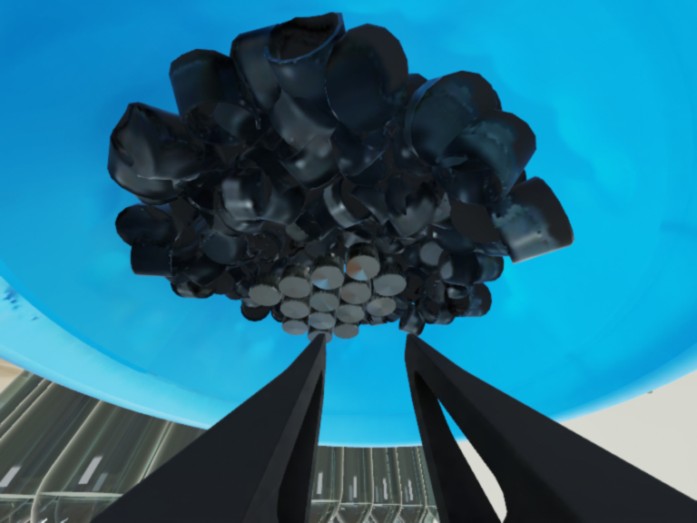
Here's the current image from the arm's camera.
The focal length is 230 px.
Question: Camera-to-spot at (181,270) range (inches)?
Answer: 6.7 inches

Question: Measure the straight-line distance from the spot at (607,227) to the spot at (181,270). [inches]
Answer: 9.8 inches

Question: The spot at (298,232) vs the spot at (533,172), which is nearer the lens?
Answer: the spot at (533,172)

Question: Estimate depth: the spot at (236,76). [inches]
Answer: 3.5 inches

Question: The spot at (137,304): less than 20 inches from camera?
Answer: yes

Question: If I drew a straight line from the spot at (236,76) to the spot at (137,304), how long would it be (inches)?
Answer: 6.9 inches

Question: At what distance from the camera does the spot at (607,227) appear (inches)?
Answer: 3.8 inches

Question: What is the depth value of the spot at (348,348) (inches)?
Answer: 10.7 inches

